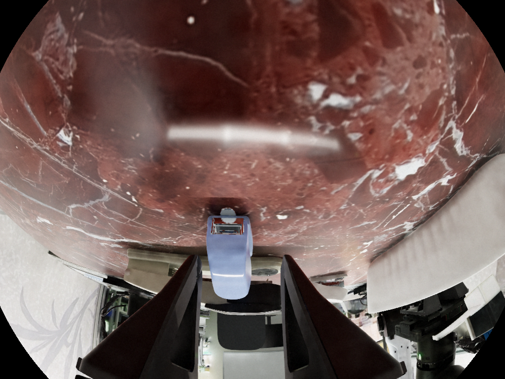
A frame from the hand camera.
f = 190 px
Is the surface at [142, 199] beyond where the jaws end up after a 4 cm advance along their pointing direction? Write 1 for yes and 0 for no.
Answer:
0
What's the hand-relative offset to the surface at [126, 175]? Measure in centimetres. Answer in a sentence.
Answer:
You'd move 5.4 cm left, 5.1 cm up and 1.0 cm forward.
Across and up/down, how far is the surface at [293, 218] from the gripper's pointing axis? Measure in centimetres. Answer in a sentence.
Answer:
Aligning the claw with the surface at [293, 218] in the tool frame takes 3.2 cm right and 1.5 cm up.
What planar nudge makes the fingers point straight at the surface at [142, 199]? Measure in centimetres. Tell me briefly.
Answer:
5.3 cm left and 3.4 cm up, then it's aligned.
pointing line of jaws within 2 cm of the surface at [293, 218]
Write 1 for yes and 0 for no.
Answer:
0
